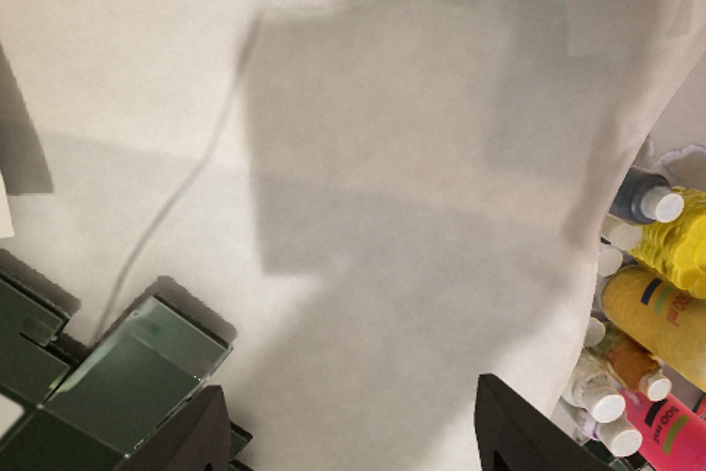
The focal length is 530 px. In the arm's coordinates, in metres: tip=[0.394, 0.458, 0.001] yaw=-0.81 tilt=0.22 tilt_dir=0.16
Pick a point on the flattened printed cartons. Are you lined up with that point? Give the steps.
Flattened printed cartons: pixel (18, 283)
Going straight down, the gripper lands at: (321, 273)
Error right in the picture ~ -0.090 m
Error up in the picture ~ 0.007 m
Picture right, in the arm's axes = (cos(yaw), sin(yaw)) = (cos(-0.81), sin(-0.81)) = (0.689, -0.724)
Picture up, in the arm's axes = (-sin(yaw), cos(yaw)) = (0.724, 0.689)
Move = error right * picture right + error up * picture up = -0.090 * (0.689, -0.724) + 0.007 * (0.724, 0.689) = (-0.057, 0.070) m
Goal = tip + move = (0.394, 0.458) + (-0.057, 0.070) = (0.337, 0.528) m
Length of the move = sqrt((-0.057)**2 + 0.070**2) = 0.090 m
Lined up (within 0.02 m)? 0.090 >= 0.02, so no
